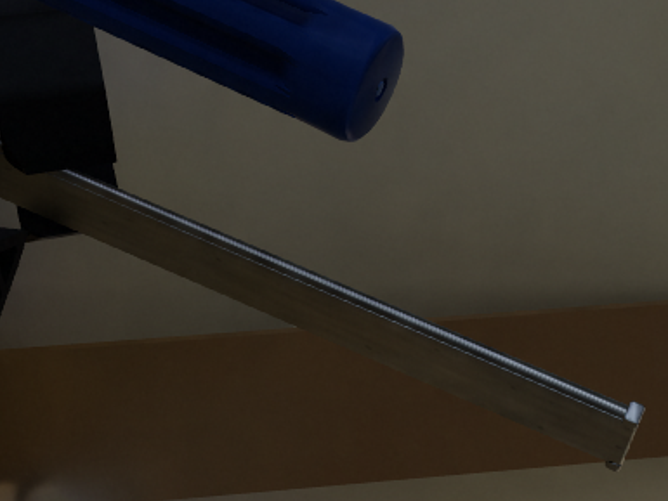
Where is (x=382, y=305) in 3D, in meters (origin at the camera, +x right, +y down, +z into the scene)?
(0.012, 0.014, 0.330)

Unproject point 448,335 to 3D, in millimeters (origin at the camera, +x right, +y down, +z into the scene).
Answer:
(28, 21, 326)

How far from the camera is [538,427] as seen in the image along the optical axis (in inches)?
13.15

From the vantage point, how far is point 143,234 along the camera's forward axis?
354mm

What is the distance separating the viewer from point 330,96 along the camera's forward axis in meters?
0.243

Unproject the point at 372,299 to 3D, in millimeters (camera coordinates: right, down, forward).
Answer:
(9, 12, 331)

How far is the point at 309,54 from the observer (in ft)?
0.799

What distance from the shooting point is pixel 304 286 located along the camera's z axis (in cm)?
33.6

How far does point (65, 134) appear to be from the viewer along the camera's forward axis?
1.147 feet

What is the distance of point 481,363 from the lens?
32.4 centimetres

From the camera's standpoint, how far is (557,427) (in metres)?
0.330

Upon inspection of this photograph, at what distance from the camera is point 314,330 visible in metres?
0.350
